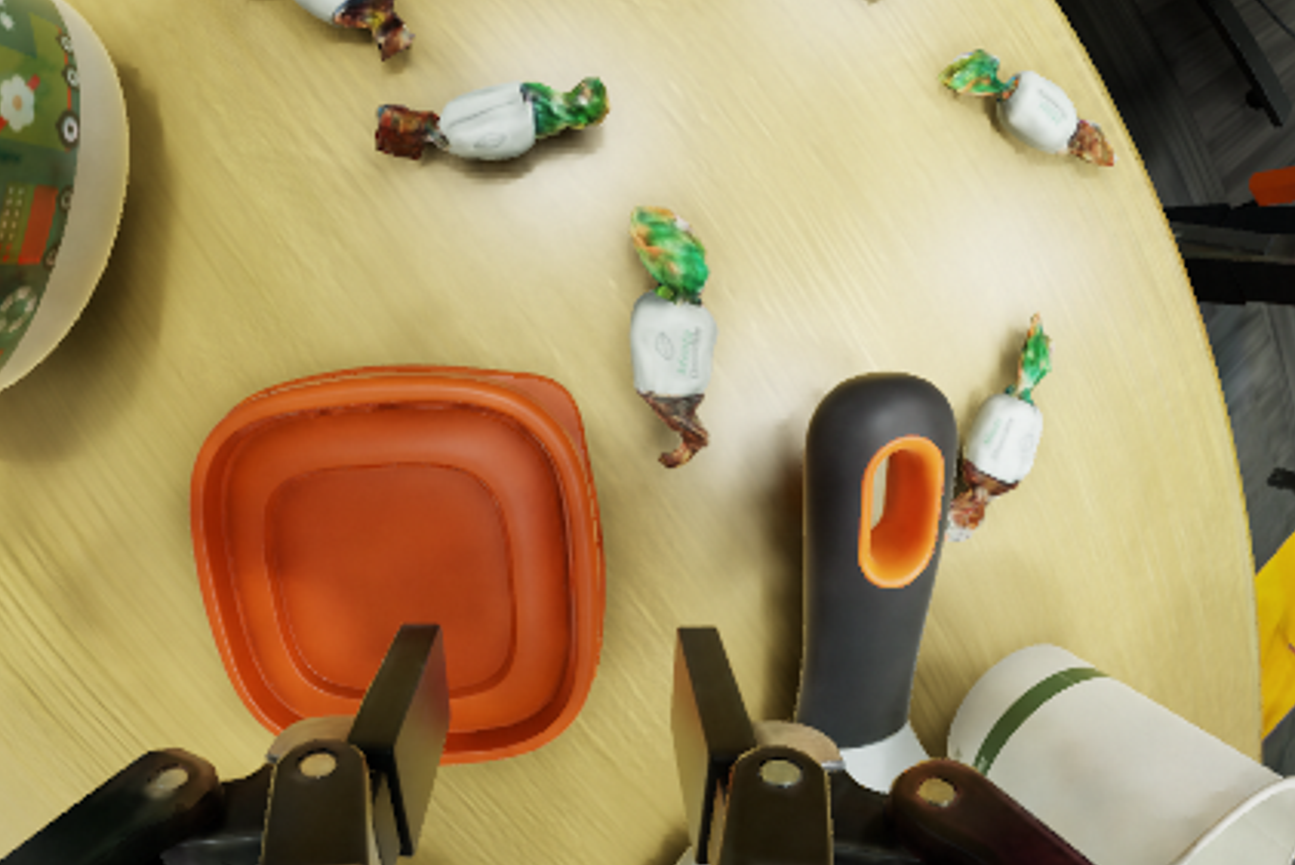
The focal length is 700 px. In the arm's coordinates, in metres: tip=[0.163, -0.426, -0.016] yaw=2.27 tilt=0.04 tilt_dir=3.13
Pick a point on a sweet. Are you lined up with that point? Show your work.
Sweet: pixel (662, 235)
Going straight down, the gripper lands at: (561, 551)
Gap right in the image: about 0.024 m
Gap up in the image: about 0.079 m
Image right, in the arm's axes = (cos(yaw), sin(yaw)) = (cos(2.27), sin(2.27)) = (-0.644, 0.765)
Image up, in the arm's axes = (-sin(yaw), cos(yaw)) = (-0.765, -0.644)
Move = gap right * image right + gap up * image up = 0.024 * (-0.644, 0.765) + 0.079 * (-0.765, -0.644) = (-0.076, -0.033) m
Goal = tip + move = (0.163, -0.426) + (-0.076, -0.033) = (0.087, -0.459) m
Distance to move = sqrt((-0.076)^2 + (-0.033)^2) = 0.083 m
Lined up (within 0.02 m)? 0.083 >= 0.02, so no
